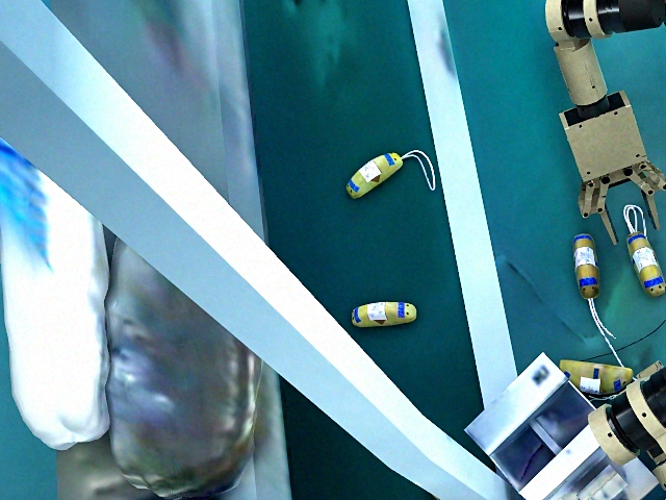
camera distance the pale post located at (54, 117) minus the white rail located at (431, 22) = -1.29 m
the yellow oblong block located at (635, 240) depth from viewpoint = 1.52 m
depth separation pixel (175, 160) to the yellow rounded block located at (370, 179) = 1.09 m
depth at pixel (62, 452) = 1.71 m
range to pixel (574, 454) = 1.33 m
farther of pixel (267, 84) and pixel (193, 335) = pixel (267, 84)
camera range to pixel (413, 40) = 1.81 m
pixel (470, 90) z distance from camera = 1.73 m
